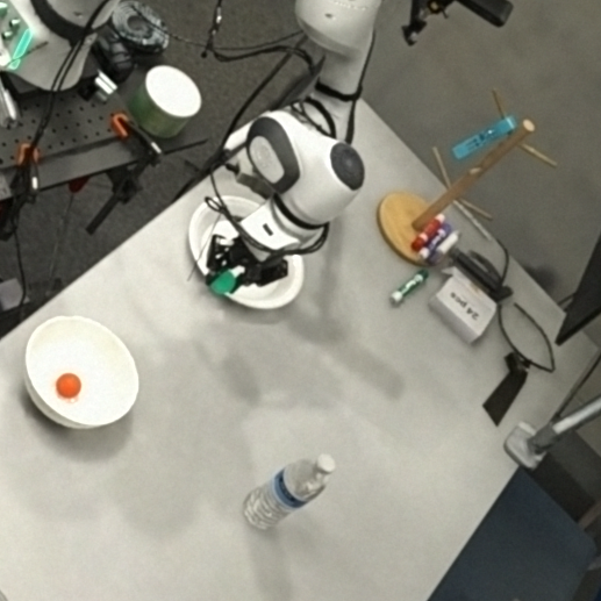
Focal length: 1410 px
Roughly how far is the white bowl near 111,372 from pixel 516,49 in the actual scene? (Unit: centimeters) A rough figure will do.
The distance is about 154 centimetres.
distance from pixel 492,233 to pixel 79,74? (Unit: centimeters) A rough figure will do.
They're about 152 centimetres apart.
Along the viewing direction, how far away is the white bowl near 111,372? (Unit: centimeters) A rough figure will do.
Roughly 213 centimetres from the viewpoint.
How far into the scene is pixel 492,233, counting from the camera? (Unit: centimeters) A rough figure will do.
Close to 355 centimetres.
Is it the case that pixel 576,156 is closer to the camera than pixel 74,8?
No.
